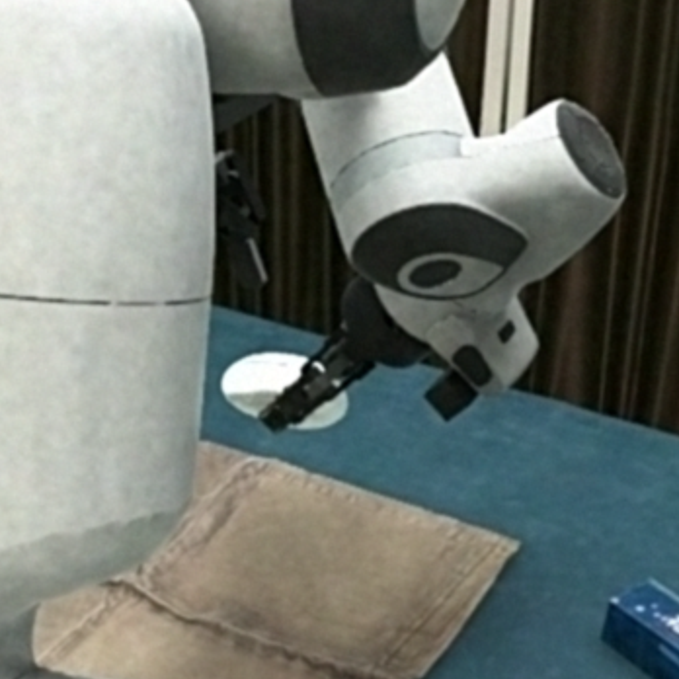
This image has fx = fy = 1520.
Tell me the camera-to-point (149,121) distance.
0.460 metres
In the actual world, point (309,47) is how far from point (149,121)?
0.081 metres
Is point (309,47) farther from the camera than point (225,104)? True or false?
False
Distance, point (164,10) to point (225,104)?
0.592 metres
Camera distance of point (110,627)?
1.150 metres
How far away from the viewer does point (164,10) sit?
0.469 metres
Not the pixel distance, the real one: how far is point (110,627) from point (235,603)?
0.101 metres
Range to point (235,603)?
1.182 metres
